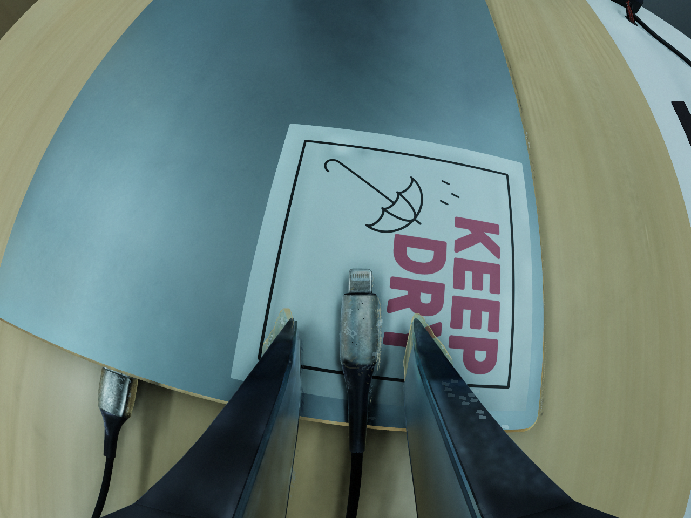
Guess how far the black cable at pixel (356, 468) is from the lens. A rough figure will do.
Looks like 0.08 meters.
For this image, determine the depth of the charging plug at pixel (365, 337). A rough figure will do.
About 0.09 meters from the camera.
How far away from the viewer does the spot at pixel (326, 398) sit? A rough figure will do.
0.09 meters.
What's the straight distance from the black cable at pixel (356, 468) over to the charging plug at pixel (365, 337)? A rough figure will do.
0.04 meters
